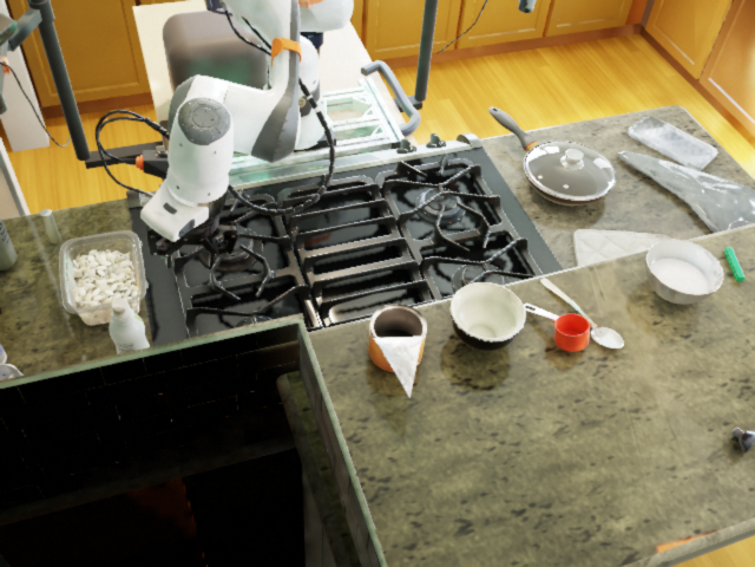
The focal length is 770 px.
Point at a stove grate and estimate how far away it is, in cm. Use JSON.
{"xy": [337, 251], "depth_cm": 146.0}
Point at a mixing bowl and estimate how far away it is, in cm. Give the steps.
Location: (673, 264)
Endpoints: (646, 272), (723, 272)
Span in pixels = 723 - 646 = 77 px
Actual span ~ 12.7 cm
Distance = focal length * actual span / span in pixels = 770 * 12.7 / 77 = 127.0 cm
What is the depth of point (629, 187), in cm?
172.2
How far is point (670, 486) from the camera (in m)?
1.046
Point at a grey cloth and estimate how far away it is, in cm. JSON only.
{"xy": [706, 193], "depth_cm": 168.6}
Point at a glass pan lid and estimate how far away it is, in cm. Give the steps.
Location: (588, 175)
Endpoints: (526, 170), (613, 170)
Span in pixels = 613 - 526 = 87 px
Actual span ~ 19.1 cm
Distance = focal length * actual span / span in pixels = 770 * 19.1 / 87 = 169.0 cm
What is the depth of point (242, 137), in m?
1.103
